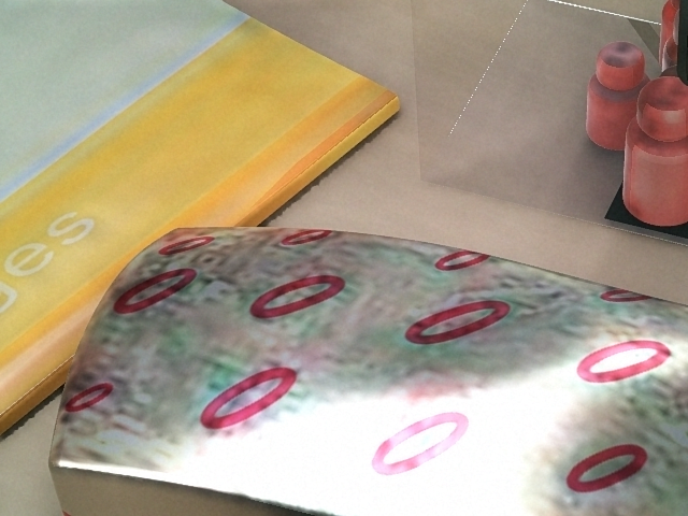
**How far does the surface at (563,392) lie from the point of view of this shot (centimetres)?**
50

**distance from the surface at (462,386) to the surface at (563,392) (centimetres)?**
2

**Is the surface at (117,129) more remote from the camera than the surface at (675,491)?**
yep

